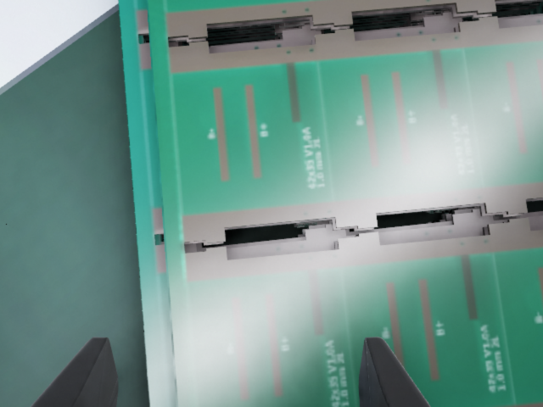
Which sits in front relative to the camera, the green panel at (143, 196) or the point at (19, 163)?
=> the green panel at (143, 196)
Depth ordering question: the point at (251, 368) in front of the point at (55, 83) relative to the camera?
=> yes
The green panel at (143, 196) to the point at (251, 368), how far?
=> 4.7 centimeters
